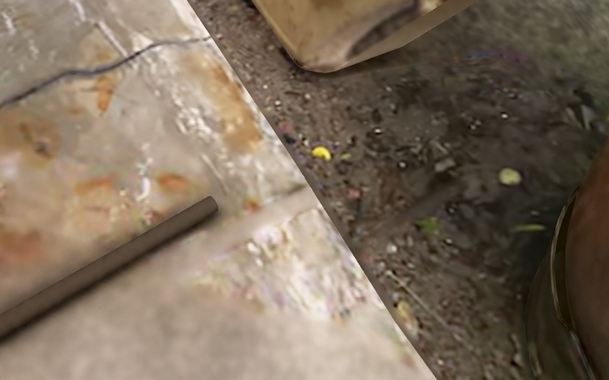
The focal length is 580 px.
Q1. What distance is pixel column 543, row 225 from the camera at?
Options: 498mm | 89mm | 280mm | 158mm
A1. 498mm

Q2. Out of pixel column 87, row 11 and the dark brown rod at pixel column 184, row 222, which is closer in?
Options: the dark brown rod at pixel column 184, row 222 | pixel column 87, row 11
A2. the dark brown rod at pixel column 184, row 222

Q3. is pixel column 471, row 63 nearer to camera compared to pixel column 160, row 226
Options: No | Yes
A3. No

